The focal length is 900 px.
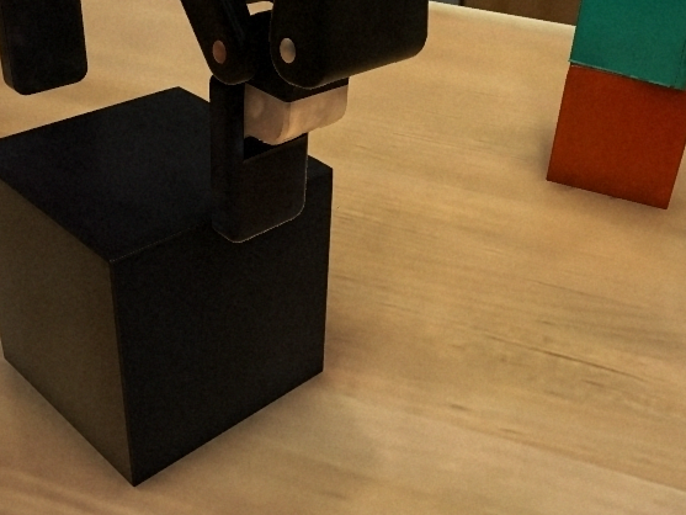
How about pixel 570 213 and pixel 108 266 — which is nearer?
pixel 108 266

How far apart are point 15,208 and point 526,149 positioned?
0.793 feet

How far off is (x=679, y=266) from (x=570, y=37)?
23.4 cm

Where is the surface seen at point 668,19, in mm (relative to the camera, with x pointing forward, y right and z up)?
(318, 117, 86)

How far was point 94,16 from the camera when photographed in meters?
0.500

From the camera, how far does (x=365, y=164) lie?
375 millimetres

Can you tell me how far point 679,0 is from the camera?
313mm

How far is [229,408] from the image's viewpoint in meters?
0.241

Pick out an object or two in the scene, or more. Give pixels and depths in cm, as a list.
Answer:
- red block (639,137): 34.6 cm
- green block (675,24): 31.7 cm
- black block (60,207): 20.6 cm

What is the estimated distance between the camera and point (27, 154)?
0.225 meters

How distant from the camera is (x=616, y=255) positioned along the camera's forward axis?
0.327m

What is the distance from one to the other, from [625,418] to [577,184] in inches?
5.27

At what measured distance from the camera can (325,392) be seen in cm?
26.0

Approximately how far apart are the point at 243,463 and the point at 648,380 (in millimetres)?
125

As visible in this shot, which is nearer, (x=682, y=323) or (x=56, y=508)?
(x=56, y=508)

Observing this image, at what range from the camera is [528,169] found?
0.379 metres

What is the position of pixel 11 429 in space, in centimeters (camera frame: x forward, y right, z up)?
(24.2, -8.7, -4.5)

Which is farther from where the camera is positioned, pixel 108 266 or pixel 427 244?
pixel 427 244
